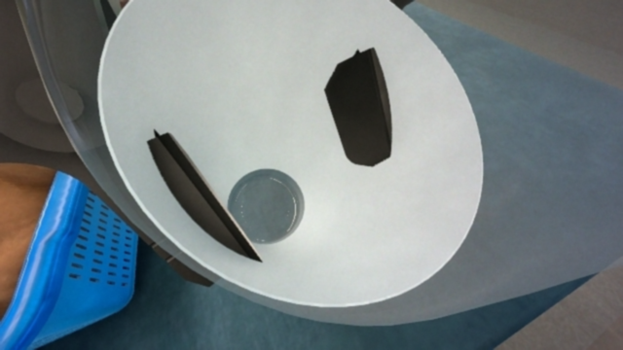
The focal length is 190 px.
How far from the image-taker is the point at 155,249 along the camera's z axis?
0.035m

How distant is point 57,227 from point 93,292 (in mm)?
64

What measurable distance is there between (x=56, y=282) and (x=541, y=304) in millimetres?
350

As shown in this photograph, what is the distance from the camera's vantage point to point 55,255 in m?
0.114

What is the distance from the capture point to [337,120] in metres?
0.074

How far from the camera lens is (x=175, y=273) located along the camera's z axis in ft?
0.657

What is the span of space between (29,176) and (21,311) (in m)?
0.092

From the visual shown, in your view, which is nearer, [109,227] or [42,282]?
[42,282]

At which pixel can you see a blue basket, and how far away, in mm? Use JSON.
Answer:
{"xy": [57, 306], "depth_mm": 121}

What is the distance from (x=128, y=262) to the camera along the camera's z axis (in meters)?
0.189

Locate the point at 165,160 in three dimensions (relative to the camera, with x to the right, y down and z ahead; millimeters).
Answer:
(-24, -2, 31)

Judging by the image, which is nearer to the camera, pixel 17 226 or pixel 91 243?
pixel 17 226

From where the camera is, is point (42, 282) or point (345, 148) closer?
point (345, 148)

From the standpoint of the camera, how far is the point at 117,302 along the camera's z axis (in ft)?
0.550

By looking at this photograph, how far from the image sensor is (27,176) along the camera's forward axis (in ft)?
0.433

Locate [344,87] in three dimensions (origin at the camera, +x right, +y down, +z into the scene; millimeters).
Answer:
(11, -29, 63)

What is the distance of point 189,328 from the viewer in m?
0.176

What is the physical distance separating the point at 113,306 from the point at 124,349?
4.4 cm
